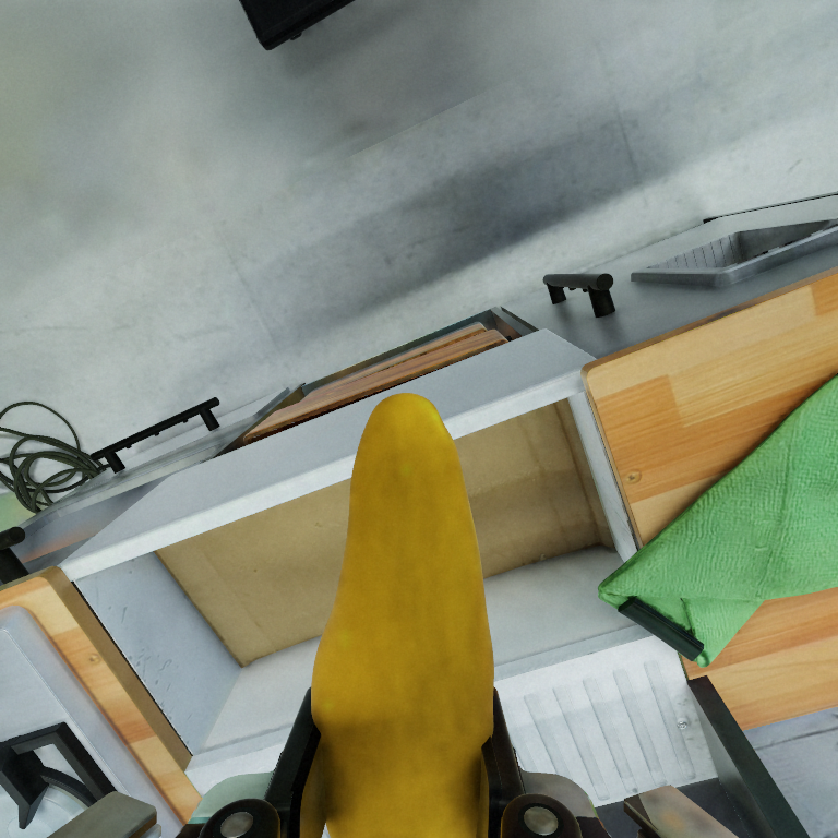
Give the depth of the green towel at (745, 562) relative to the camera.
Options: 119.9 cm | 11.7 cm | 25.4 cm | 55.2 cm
25.4 cm
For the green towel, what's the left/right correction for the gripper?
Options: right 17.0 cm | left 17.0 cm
right 17.0 cm
